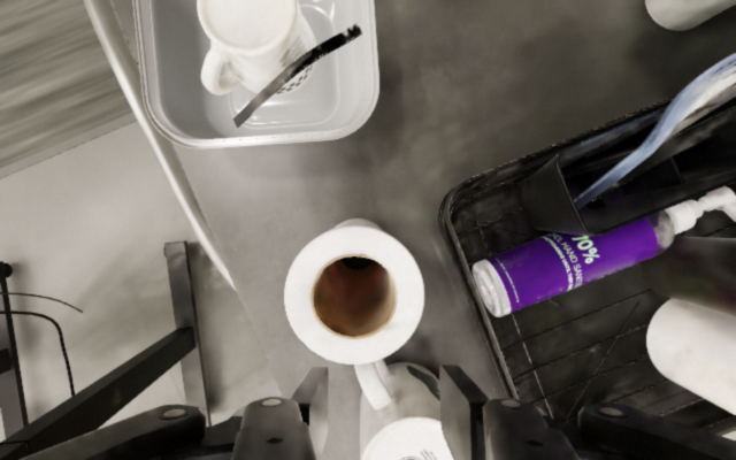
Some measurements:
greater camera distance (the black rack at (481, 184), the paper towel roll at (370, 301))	The black rack.
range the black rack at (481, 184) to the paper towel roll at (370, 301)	0.12 meters.
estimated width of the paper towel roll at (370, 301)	0.06 meters.
